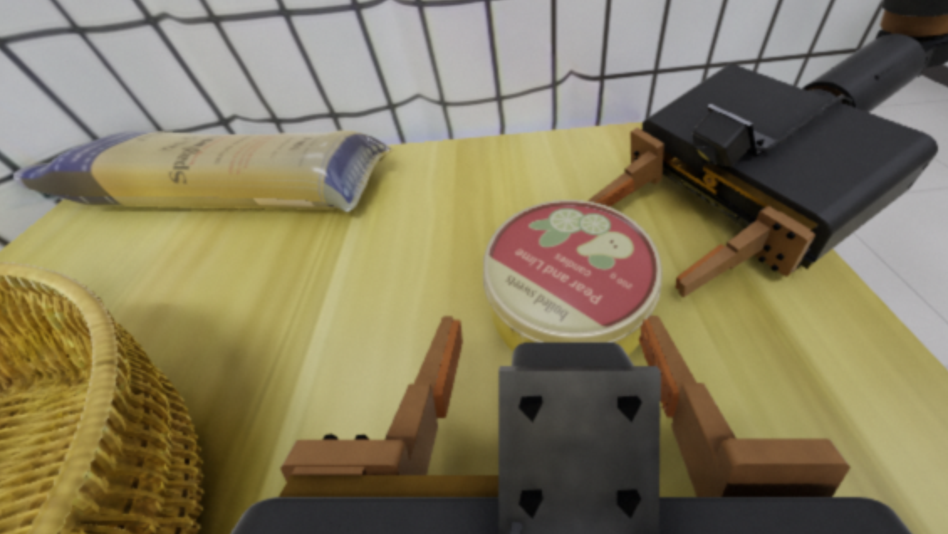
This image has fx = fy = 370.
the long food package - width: 5.9 cm
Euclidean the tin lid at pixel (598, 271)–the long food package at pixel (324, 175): 21.2 cm
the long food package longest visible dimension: 27.7 cm
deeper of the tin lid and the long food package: the long food package
